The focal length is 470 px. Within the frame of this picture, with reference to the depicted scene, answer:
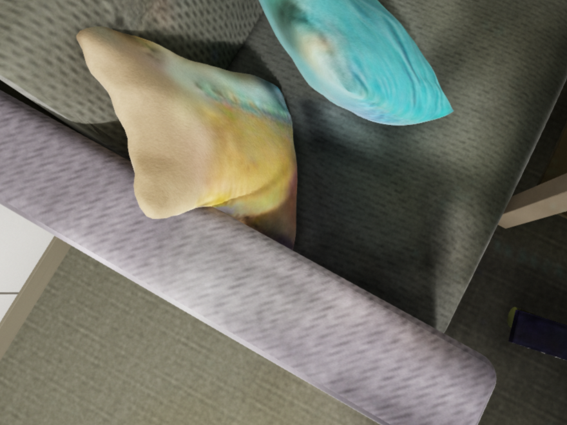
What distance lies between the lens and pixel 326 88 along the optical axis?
0.542 meters

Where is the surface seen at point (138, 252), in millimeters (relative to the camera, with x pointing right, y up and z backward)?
(-164, -46, -524)

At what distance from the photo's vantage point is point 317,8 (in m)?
0.529

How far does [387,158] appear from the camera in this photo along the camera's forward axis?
0.747m

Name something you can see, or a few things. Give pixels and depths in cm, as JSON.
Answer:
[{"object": "teal pillow", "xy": [361, 41], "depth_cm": 53.7}, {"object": "yellow pillow", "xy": [185, 149], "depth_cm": 49.1}]

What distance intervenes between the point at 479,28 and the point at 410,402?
619 mm

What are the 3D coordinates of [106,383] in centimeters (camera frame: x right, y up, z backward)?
(-42.5, -41.0, -111.5)

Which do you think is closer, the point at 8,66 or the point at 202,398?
the point at 8,66

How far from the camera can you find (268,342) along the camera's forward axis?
0.513m

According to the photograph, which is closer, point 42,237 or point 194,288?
point 194,288

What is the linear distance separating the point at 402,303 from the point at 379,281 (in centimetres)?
4.9

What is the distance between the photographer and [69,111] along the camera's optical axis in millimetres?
544

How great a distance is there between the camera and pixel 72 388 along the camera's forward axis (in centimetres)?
111.5

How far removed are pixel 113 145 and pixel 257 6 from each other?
1.100ft

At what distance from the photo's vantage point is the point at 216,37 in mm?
704

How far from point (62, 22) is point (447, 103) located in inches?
19.94

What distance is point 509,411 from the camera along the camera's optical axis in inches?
43.10

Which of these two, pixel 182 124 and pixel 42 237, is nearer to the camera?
pixel 182 124
